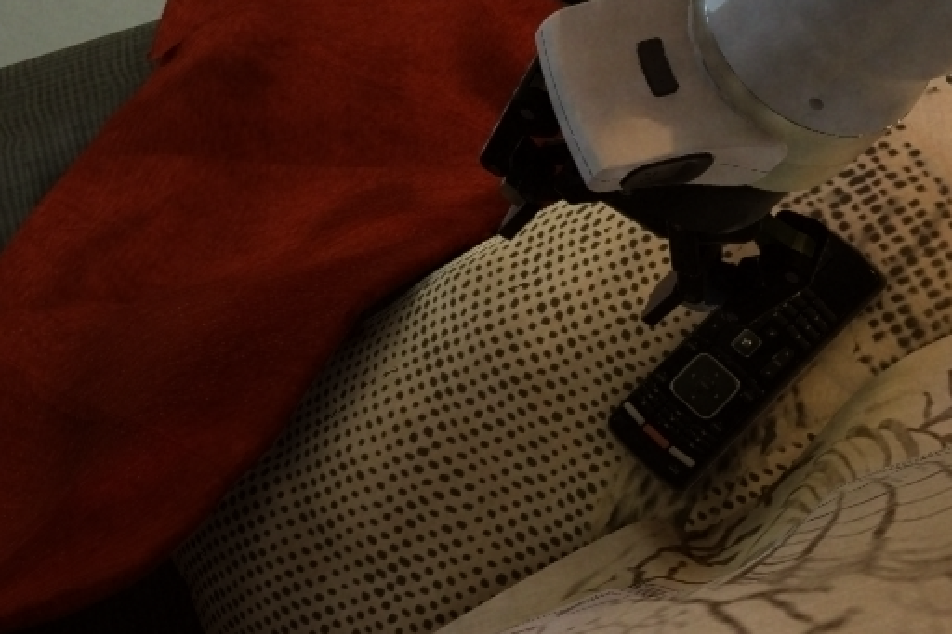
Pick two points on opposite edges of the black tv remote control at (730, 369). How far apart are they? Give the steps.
True span: about 15.0 cm
Edge pixels: (638, 462), (855, 245)
Span in pixels = sqrt((855 - 638)^2 + (462 - 245)^2) = 307 px
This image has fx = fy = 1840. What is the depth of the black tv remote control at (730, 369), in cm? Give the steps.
Depth = focal length * true span / span in pixels = 1840 * 15.0 / 307 = 89.9 cm
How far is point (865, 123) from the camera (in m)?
0.618
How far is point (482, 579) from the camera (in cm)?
89.4
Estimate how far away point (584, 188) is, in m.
0.747
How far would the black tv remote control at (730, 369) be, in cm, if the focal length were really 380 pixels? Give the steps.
Depth = focal length * true span / span in pixels = 380 * 15.0 / 307 = 18.6 cm
